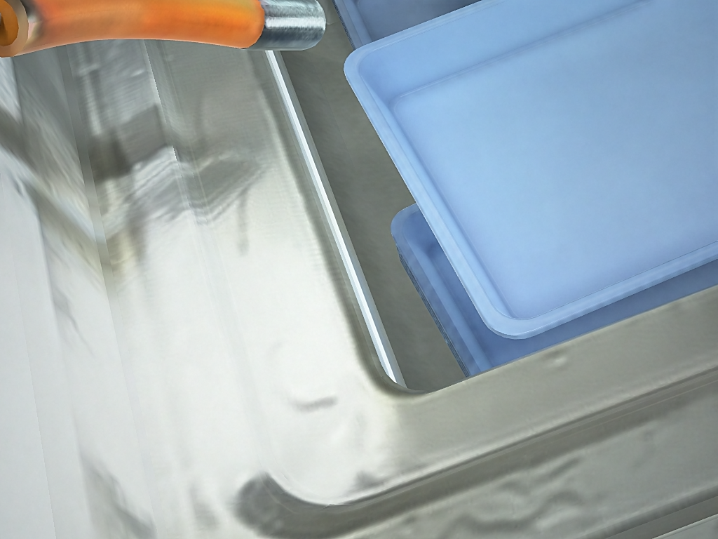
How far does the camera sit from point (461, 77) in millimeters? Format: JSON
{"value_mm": 532}

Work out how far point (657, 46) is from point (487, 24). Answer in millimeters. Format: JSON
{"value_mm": 93}

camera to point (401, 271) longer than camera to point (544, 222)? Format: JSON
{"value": true}

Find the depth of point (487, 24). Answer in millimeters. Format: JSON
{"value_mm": 525}

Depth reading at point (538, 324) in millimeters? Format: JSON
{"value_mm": 402}

